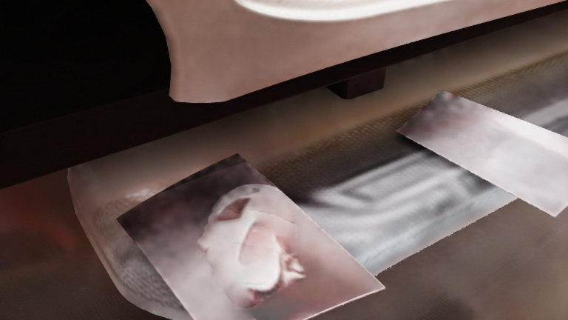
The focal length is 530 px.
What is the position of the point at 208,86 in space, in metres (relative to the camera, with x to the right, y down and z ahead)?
(-0.038, -0.037, 0.270)

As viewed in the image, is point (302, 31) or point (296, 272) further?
point (296, 272)

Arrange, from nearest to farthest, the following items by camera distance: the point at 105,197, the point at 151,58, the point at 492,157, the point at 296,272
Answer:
the point at 296,272, the point at 151,58, the point at 105,197, the point at 492,157

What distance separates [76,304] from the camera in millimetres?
738

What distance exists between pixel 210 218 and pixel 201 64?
109 mm

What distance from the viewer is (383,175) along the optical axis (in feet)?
1.242

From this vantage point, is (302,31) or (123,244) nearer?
(302,31)

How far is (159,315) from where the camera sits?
12.73 inches

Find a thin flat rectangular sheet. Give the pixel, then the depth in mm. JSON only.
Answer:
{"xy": [469, 128], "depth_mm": 432}

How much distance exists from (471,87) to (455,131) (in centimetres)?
9.6

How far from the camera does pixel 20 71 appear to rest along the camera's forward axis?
29.4 centimetres

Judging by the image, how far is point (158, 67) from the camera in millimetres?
310

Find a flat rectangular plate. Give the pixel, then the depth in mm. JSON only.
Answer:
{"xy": [167, 250], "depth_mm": 304}

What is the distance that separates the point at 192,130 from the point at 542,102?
1.040 ft

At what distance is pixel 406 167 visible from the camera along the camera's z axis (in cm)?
38.8

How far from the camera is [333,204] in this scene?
1.146 ft

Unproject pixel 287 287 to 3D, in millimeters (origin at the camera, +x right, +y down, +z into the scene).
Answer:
(2, 68, 287)

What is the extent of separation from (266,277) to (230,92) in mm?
101

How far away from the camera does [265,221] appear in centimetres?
31.6
